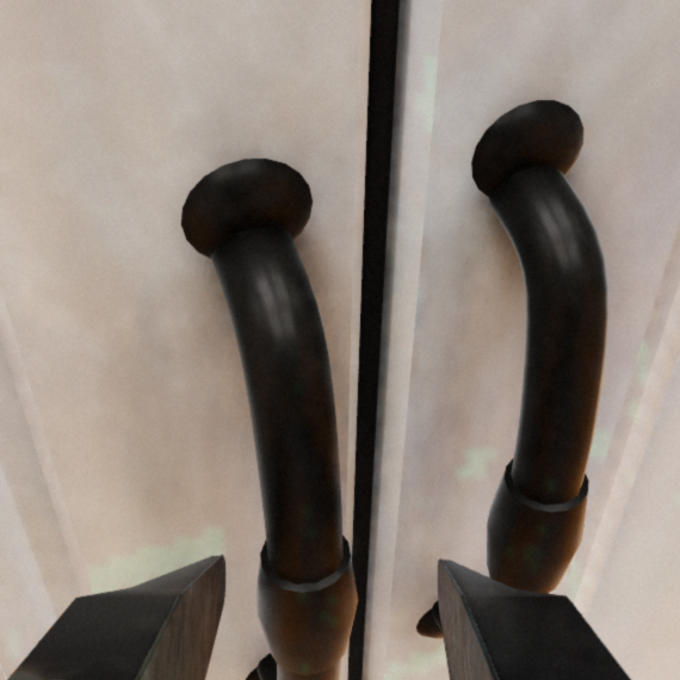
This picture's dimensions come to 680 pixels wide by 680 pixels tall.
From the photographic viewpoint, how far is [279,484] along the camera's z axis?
10.4 cm

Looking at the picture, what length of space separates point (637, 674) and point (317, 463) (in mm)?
218

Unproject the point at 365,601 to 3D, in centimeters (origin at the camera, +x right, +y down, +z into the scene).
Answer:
(0.5, 5.5, 17.7)

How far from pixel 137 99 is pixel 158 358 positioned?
0.119ft

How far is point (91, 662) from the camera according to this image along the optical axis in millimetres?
78

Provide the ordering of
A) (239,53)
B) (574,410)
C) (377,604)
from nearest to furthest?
(239,53), (574,410), (377,604)

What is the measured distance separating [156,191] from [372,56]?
0.031 meters

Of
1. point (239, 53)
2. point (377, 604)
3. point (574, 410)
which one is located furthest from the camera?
point (377, 604)

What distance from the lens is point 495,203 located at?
0.368 ft

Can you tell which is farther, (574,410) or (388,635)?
(388,635)

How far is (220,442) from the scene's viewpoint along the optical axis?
0.126 meters

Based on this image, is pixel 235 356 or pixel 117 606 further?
pixel 235 356

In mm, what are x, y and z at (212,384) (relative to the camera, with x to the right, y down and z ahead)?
(-18, 6, 119)

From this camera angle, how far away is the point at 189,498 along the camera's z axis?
131mm

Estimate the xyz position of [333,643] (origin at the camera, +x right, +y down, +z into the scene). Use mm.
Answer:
(-1, 44, 122)

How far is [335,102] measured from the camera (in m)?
0.098

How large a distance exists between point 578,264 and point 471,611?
44 mm

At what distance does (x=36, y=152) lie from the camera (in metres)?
0.090

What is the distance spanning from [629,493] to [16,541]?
135 mm

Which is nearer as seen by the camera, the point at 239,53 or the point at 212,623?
the point at 239,53

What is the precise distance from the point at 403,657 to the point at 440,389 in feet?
0.266

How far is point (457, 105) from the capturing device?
104 mm

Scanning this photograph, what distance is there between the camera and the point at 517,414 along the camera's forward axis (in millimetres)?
146
